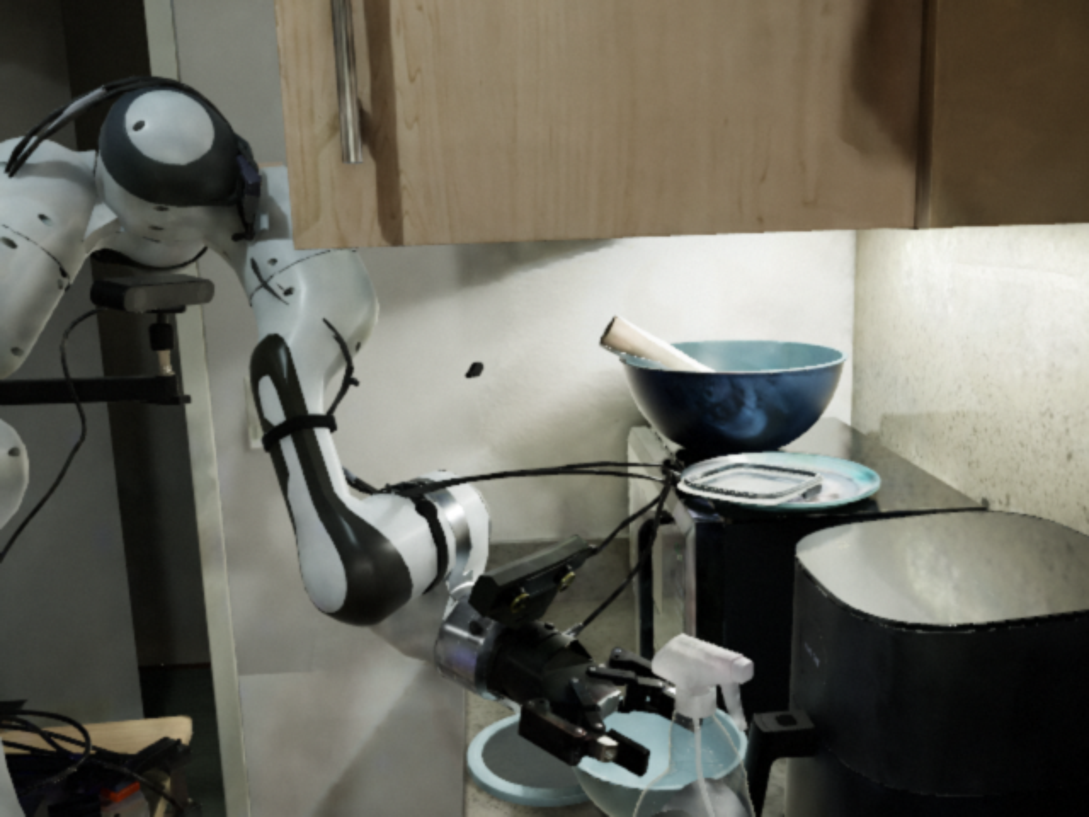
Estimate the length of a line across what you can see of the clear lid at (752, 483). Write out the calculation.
True size ~ 14.3 cm
Opposite edges: (689, 476), (821, 491)
Size in pixels = sqrt((821 - 689)**2 + (491 - 476)**2) = 133 px
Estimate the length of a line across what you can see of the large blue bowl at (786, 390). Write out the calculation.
True size ~ 24.9 cm
Opposite edges: (635, 401), (833, 393)
Size in pixels = sqrt((833 - 635)**2 + (401 - 393)**2) = 198 px
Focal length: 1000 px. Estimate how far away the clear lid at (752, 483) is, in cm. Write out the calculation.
Depth = focal length * true size / size in pixels = 1000 * 14.3 / 133 = 107.5 cm
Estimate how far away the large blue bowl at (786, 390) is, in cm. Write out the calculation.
Depth = focal length * true size / size in pixels = 1000 * 24.9 / 198 = 125.8 cm
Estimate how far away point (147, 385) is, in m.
1.176
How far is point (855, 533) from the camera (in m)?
0.961
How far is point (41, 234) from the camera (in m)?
0.804
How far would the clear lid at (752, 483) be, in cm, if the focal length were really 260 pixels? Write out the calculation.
Depth = focal length * true size / size in pixels = 260 * 14.3 / 133 = 28.0 cm
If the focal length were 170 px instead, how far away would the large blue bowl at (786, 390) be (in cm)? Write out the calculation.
Depth = focal length * true size / size in pixels = 170 * 24.9 / 198 = 21.4 cm
